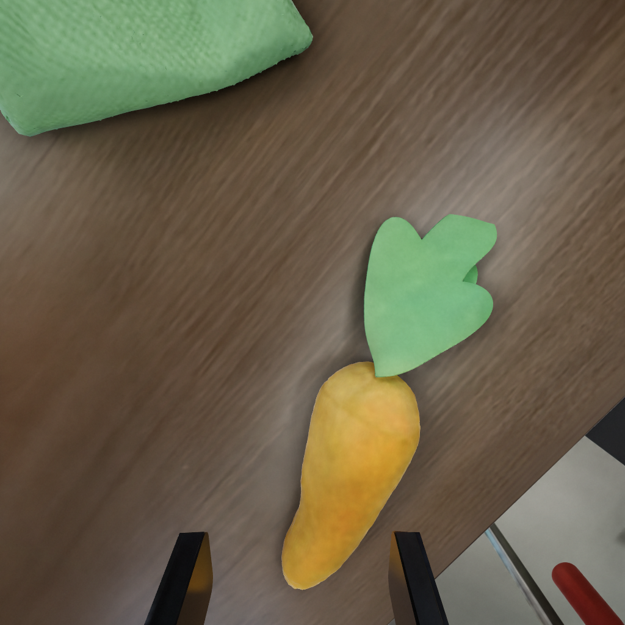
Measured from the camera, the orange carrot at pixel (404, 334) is 5 inches away.
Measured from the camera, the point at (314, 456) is 6 inches away.
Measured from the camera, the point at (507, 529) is 40 inches away.
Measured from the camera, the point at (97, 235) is 6 inches away.
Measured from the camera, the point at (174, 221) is 6 inches away.
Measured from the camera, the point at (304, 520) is 6 inches away.
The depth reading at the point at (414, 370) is 6 inches.
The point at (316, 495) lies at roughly 6 inches from the camera.
